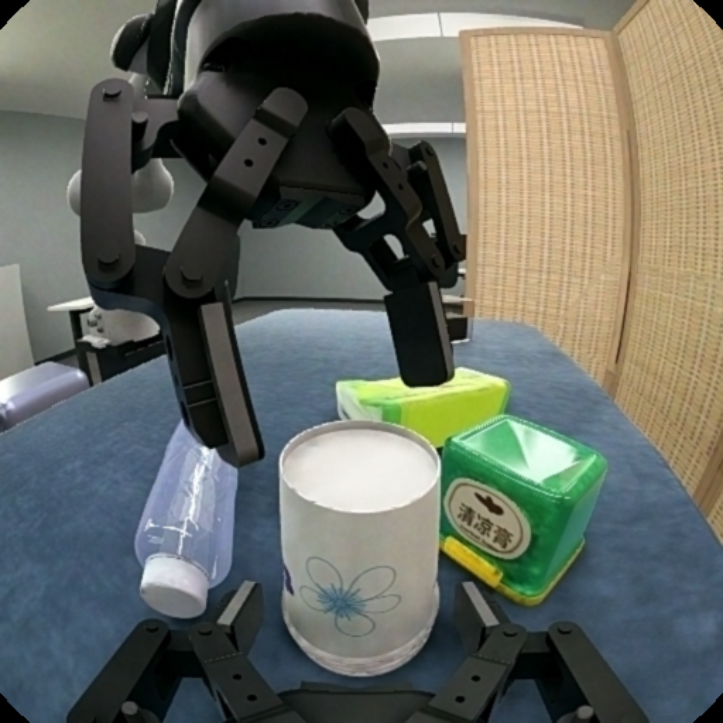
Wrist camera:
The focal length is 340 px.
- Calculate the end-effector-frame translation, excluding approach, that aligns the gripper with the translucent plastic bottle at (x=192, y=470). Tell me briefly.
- Translate 95 millimeters left and 49 millimeters up.
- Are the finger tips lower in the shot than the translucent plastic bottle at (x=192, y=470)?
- Yes.
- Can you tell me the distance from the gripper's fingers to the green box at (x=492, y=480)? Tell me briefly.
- roughly 84 millimeters
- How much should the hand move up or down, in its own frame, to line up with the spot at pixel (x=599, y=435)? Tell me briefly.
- Move the gripper 47 millimeters up.
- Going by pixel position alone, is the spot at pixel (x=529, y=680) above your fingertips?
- No.
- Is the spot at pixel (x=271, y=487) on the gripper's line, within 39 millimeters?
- no
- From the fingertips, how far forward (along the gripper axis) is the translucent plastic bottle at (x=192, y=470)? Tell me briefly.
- 36 millimeters or so.
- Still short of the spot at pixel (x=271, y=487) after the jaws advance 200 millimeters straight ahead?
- no
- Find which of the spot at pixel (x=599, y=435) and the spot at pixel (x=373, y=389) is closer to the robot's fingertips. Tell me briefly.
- Nearer: the spot at pixel (x=373, y=389)
